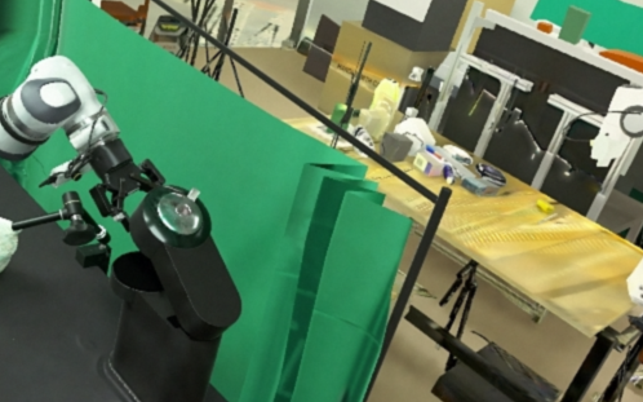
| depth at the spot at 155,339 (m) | 1.33 |
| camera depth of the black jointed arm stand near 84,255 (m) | 1.73 |
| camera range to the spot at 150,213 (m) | 1.27 |
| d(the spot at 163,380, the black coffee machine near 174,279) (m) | 0.21 |
